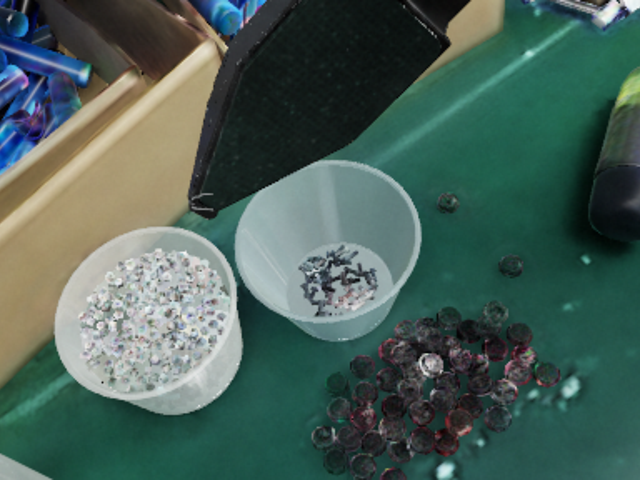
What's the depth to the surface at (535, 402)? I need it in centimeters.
About 28.3 centimetres
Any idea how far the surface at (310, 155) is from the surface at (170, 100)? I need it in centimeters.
About 18.4 centimetres
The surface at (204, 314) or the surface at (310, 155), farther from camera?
The surface at (204, 314)
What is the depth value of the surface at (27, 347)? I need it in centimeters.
About 31.4 centimetres
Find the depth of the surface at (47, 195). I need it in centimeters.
About 27.9 centimetres
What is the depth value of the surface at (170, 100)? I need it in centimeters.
About 30.3 centimetres
